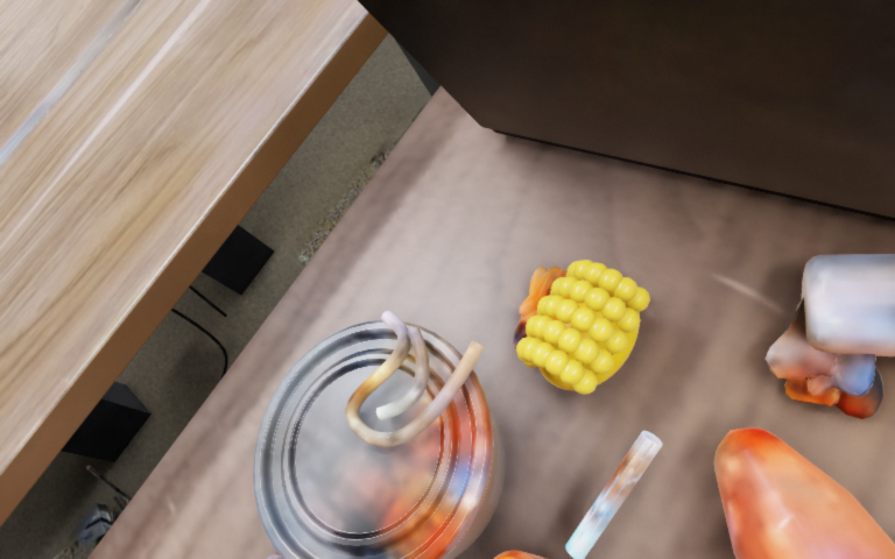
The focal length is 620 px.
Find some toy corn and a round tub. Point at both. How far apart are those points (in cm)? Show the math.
Toy corn: pixel (576, 356), depth ≈ 30.1 cm
Round tub: pixel (406, 411), depth ≈ 31.1 cm
Offset across the image ≈ 8.8 cm
Depth offset = 31.1 - 30.1 = 1.0 cm
Straight-line distance = sqrt(offset across the image^2 + depth offset^2) = sqrt(8.8^2 + 1.0^2) = 8.9 cm
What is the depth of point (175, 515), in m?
0.41
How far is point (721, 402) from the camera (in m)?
0.31
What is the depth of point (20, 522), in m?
1.56
